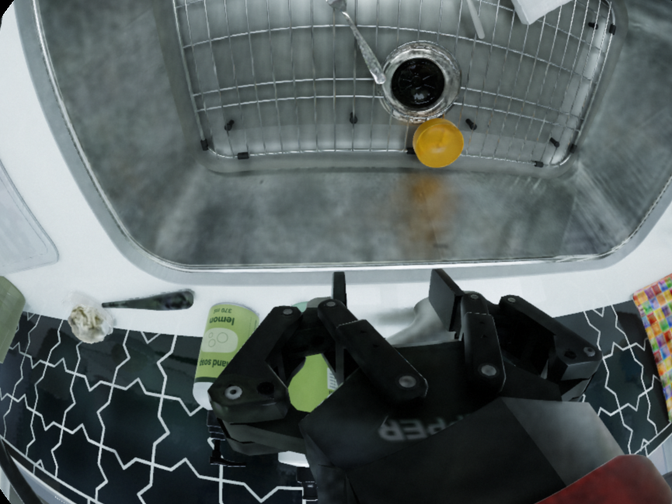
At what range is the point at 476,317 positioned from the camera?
0.098 meters

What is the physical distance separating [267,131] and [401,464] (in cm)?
45.7

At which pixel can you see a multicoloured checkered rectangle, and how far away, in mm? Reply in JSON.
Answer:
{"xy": [661, 296], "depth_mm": 337}

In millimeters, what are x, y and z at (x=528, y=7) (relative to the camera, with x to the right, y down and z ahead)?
(245, -317, 210)

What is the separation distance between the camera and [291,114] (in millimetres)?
398

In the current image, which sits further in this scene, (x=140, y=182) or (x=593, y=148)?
(x=593, y=148)

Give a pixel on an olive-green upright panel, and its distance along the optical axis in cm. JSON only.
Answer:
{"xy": [21, 302], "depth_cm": 32.7}

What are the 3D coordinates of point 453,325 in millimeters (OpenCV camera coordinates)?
(60, 38, 134)

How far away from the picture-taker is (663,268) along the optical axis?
322 mm

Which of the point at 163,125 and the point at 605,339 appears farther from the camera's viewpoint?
the point at 605,339

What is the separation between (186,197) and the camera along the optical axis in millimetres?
365

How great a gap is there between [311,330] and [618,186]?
529 mm

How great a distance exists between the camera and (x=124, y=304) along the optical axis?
12.48 inches

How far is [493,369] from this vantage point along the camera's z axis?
70mm

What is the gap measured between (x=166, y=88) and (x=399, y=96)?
13.41 inches

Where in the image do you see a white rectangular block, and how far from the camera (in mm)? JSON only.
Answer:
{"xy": [534, 2], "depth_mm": 203}

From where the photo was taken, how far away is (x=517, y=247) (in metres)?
0.325

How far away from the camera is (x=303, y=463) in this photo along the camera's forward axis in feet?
0.672

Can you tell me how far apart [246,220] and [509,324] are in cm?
32.1

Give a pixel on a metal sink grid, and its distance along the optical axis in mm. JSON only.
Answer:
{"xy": [536, 163], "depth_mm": 420}

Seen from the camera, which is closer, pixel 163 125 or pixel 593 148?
pixel 163 125
